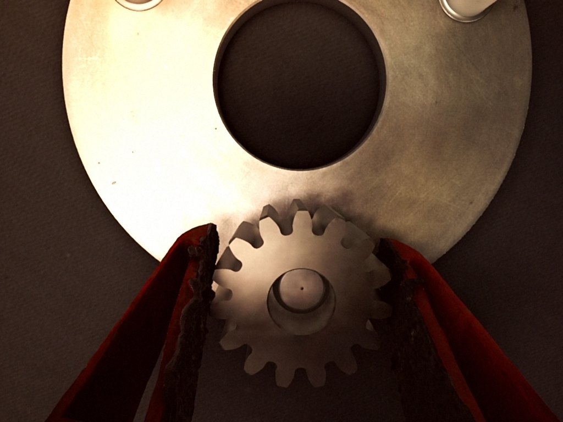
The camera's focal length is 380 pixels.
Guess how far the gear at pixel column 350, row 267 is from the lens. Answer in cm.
Looks like 8.5 cm.
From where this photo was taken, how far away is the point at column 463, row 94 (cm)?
11.3 cm.
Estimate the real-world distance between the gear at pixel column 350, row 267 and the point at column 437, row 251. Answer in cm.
roughly 4.7 cm
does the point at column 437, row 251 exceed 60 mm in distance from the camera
Yes.
